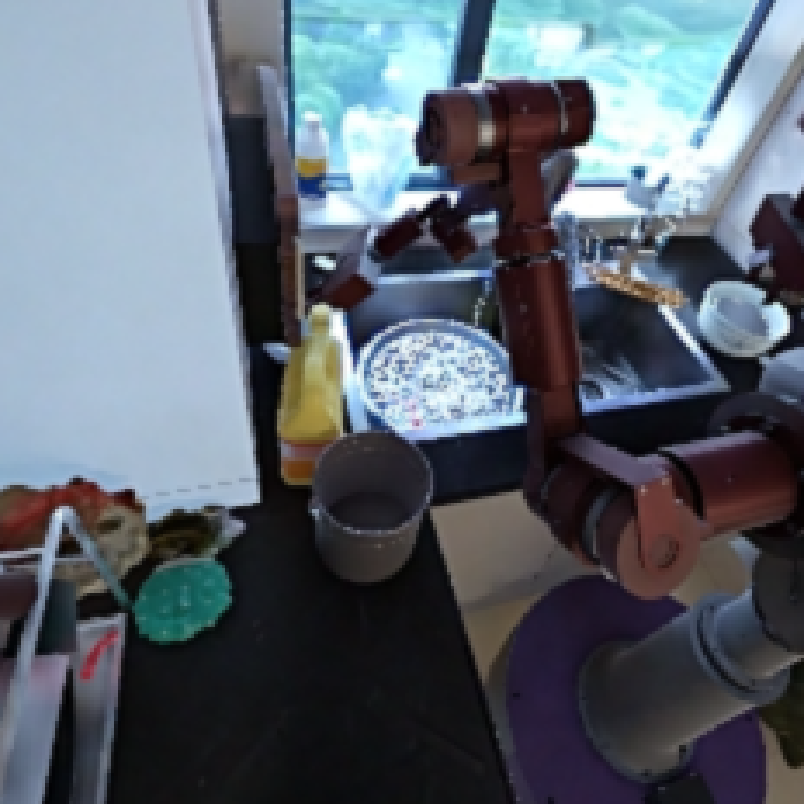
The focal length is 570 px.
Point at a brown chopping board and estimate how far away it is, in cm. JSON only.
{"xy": [289, 268], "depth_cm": 70.3}
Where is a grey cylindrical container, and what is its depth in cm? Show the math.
Pixel: (376, 525)
Edges: (340, 578), (389, 433)
Apparent size = √((389 − 340)² + (578 − 433)²) = 153 px
Actual size ≈ 20.1 cm
Depth = focal length × actual size / apparent size = 570 × 20.1 / 153 = 74.9 cm
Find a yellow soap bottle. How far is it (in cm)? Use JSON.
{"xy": [306, 400], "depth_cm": 71.1}
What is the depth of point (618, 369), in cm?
142.5
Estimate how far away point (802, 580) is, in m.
0.680
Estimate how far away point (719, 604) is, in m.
0.908
